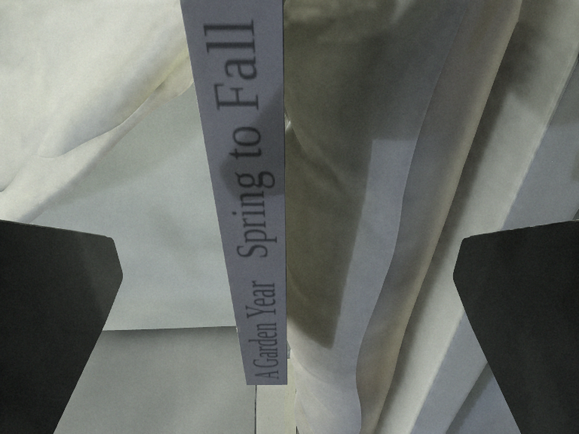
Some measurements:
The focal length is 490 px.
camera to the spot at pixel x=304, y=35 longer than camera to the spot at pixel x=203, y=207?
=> no
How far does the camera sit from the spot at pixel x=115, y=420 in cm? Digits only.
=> 97.6
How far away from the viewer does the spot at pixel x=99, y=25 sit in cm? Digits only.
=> 35.2
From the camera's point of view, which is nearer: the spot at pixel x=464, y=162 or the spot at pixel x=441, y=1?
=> spot at pixel x=441, y=1
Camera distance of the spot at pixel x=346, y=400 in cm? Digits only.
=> 26.2
